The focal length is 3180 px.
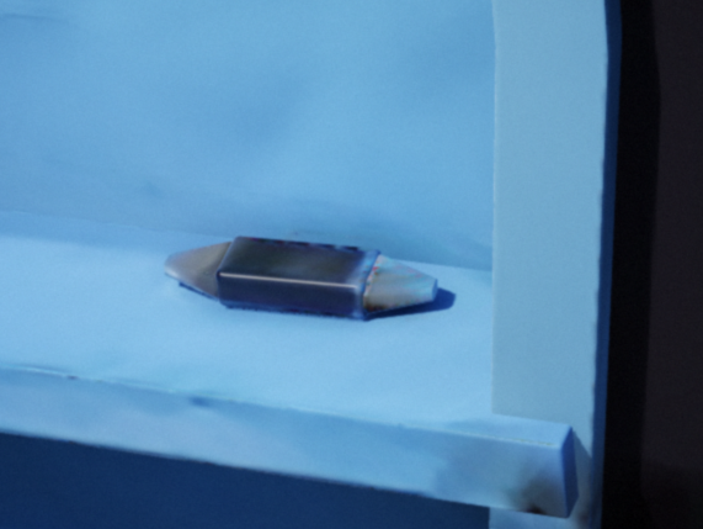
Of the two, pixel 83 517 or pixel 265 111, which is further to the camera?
pixel 83 517

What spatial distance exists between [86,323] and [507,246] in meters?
0.133

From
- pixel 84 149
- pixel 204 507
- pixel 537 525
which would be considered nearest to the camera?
pixel 537 525

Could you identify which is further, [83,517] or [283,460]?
[83,517]

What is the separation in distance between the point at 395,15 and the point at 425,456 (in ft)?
0.359

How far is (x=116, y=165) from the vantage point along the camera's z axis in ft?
2.788

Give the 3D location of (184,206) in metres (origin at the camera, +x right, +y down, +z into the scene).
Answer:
(-0.045, -0.015, 0.850)

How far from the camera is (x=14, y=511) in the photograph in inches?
37.18

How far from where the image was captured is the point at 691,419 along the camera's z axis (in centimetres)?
77.3

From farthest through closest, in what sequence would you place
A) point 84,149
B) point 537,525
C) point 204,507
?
point 204,507 > point 84,149 > point 537,525

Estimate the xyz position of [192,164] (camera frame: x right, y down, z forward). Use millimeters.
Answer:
(-42, -26, 841)

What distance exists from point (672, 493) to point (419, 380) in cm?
6.9

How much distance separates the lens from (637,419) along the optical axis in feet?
2.554

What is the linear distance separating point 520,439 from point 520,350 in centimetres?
2.2

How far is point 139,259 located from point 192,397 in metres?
0.064

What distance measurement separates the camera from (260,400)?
2.593ft

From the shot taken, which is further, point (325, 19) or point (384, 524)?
point (384, 524)

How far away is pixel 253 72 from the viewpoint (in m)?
0.815

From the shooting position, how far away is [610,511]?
800mm

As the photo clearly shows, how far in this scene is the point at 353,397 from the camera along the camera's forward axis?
78.8cm

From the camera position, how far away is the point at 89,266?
0.846 m

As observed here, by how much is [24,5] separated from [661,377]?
19.5cm

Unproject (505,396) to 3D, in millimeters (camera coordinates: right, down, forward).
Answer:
(37, 32, 773)
